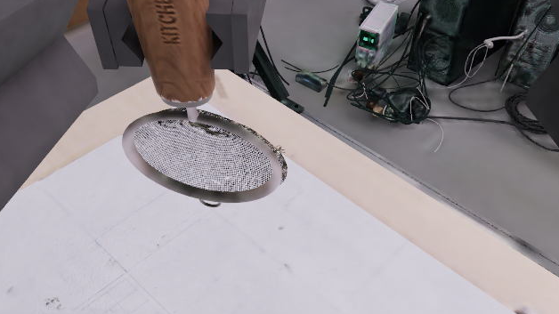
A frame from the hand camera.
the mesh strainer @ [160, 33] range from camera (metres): 0.167
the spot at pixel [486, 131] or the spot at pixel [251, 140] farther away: spot at pixel [486, 131]
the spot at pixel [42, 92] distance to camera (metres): 0.087
